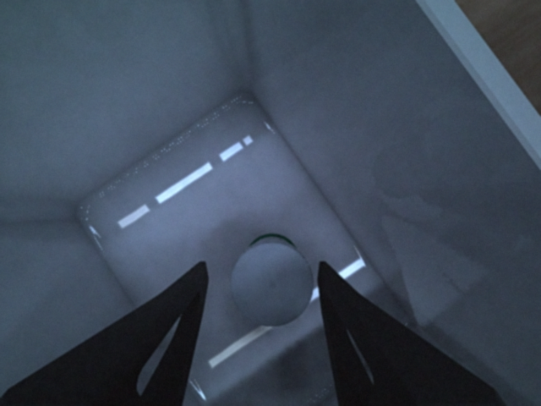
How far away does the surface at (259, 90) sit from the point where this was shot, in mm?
The depth is 145 mm.
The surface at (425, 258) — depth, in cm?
About 9.1 cm from the camera.
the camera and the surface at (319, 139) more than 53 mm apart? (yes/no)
Yes.
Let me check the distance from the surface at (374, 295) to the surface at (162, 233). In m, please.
Estimated: 0.157 m.
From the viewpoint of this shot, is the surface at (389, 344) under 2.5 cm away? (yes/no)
No.
